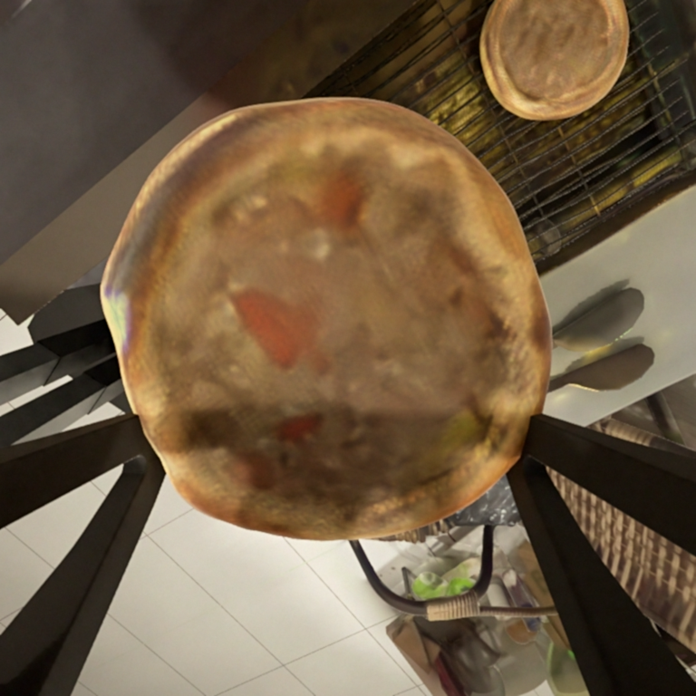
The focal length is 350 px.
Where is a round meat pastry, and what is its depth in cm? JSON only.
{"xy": [368, 304], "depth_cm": 7.8}
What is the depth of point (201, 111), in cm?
23.5
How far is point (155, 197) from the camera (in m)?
0.067
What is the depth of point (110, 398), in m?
0.735
